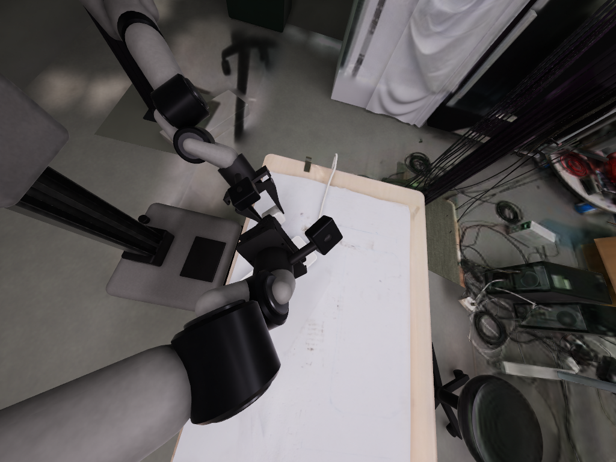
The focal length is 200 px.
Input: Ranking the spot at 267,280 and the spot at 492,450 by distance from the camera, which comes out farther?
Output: It's the spot at 492,450.
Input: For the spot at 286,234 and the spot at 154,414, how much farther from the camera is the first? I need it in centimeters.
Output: Roughly 20.6 centimetres.
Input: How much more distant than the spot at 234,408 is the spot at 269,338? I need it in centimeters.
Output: by 3.7 centimetres
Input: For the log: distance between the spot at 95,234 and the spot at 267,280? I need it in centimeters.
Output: I get 70.7 centimetres.
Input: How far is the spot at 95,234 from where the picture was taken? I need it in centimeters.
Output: 59.2 centimetres.
